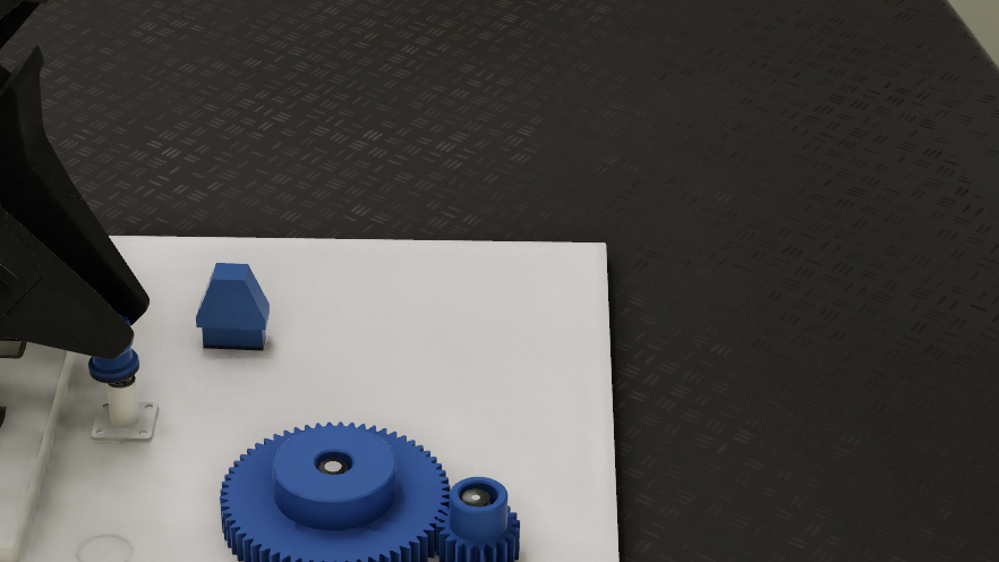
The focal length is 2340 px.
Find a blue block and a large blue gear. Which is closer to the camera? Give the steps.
Blue block: at (236, 306), depth ≈ 69.6 cm
Large blue gear: at (340, 550), depth ≈ 61.5 cm
Depths: 61.5 < 69.6
Answer: large blue gear
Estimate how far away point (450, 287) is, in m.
0.73
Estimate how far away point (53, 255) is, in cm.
63.8
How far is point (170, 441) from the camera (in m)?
0.67
